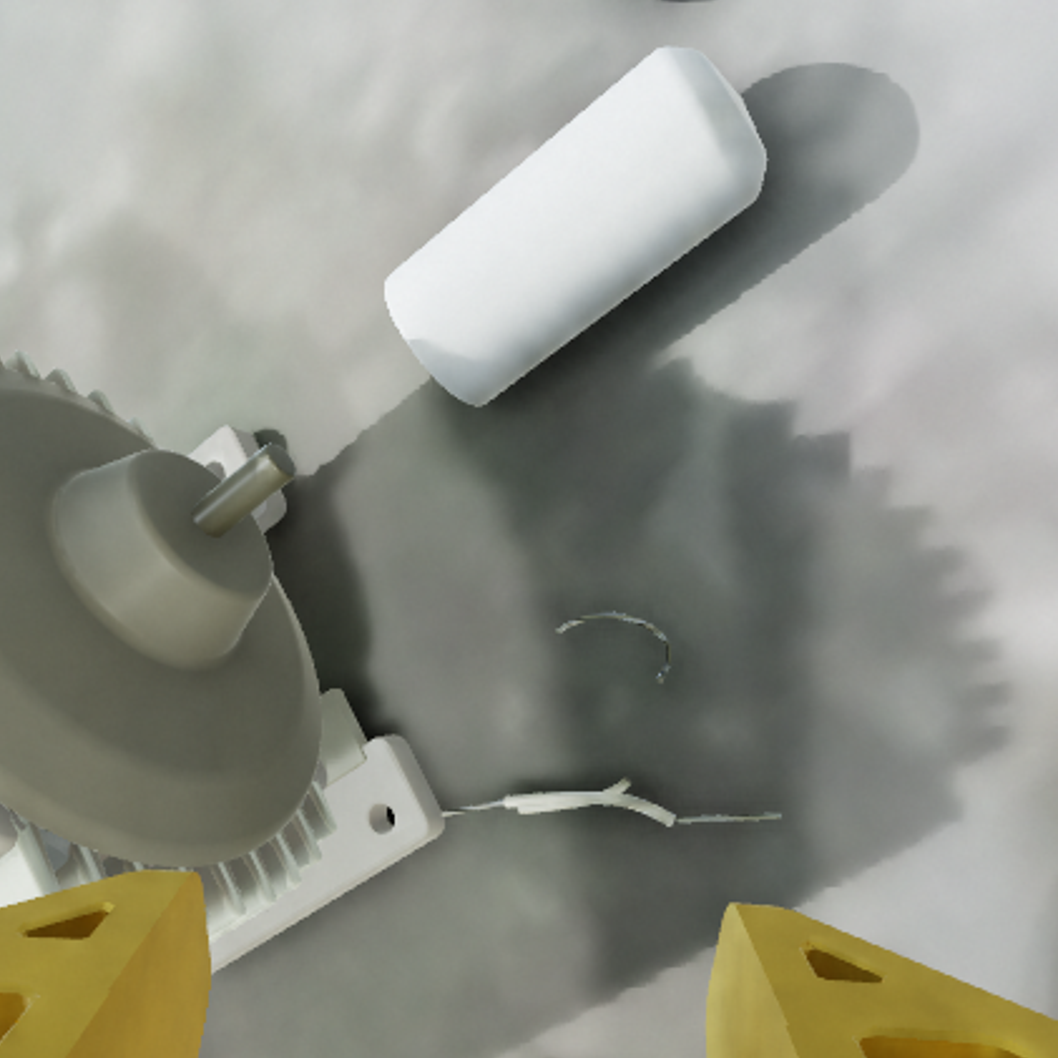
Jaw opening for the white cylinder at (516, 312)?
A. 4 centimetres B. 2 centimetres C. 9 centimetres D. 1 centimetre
A
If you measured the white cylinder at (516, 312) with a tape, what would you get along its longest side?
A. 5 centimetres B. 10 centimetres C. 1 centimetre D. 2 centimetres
B
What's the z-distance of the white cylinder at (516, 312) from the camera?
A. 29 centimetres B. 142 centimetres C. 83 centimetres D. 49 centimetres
A
